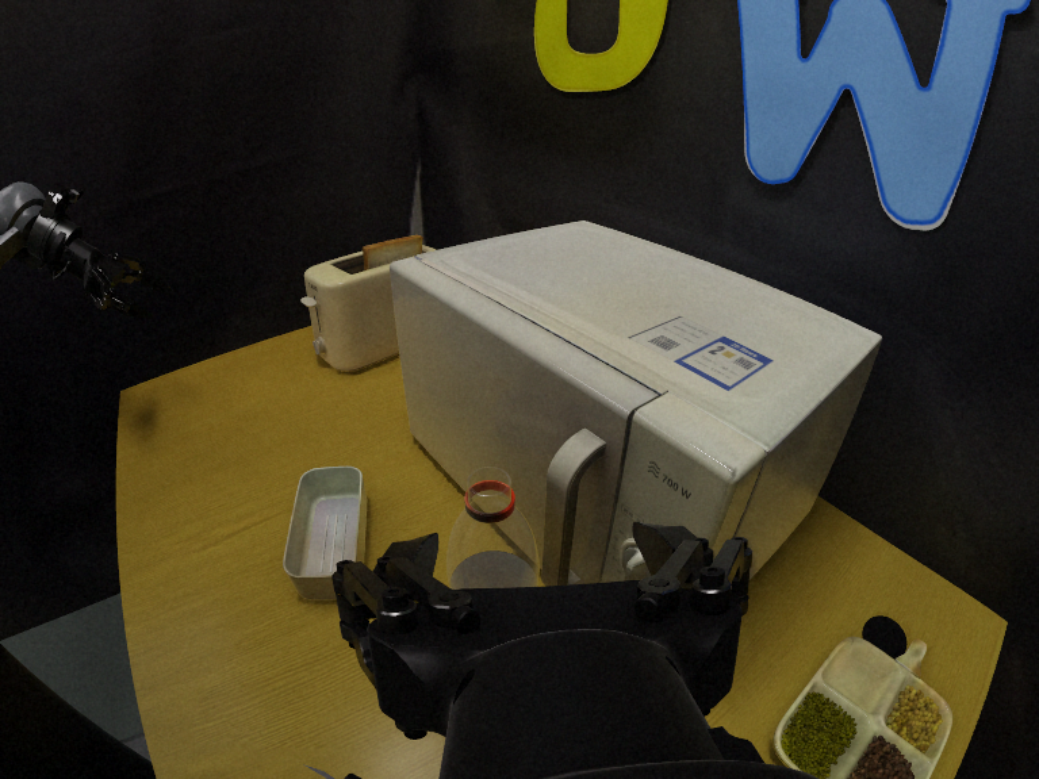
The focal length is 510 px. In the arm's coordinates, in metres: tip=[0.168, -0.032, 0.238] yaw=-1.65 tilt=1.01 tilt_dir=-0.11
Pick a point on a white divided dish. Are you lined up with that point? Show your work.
White divided dish: at (866, 686)
Where the gripper would land if it went straight down: (524, 718)
Error right in the image ≈ 0.328 m
Error up in the image ≈ -0.031 m, after correcting for the viewing angle (in raw pixels, the point is above the landing spot)
Image right, in the arm's axes = (cos(yaw), sin(yaw)) = (cos(-1.65), sin(-1.65)) = (-0.079, -0.997)
Image up, in the arm's axes = (-sin(yaw), cos(yaw)) = (0.997, -0.079)
Move = error right × image right + error up × image up = 0.328 × (-0.079, -0.997) + (-0.031) × (0.997, -0.079) = (-0.057, -0.325) m
New position = tip + move = (0.168, -0.032) + (-0.057, -0.325) = (0.111, -0.357) m
Distance to move = √((-0.057)² + (-0.325)²) = 0.330 m
Lined up (within 0.02 m)? 0.330 ≥ 0.02, so no
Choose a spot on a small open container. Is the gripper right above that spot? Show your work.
Small open container: at (314, 518)
Where the gripper would land if it went straight down: (524, 718)
Error right in the image ≈ -0.233 m
Error up in the image ≈ 0.230 m
Image right, in the arm's axes = (cos(yaw), sin(yaw)) = (cos(-1.65), sin(-1.65)) = (-0.079, -0.997)
Image up, in the arm's axes = (-sin(yaw), cos(yaw)) = (0.997, -0.079)
Move = error right × image right + error up × image up = -0.233 × (-0.079, -0.997) + 0.230 × (0.997, -0.079) = (0.248, 0.214) m
New position = tip + move = (0.168, -0.032) + (0.248, 0.214) = (0.416, 0.182) m
Distance to move = √(0.248² + 0.214²) = 0.328 m
Lined up (within 0.02 m)? 0.328 ≥ 0.02, so no
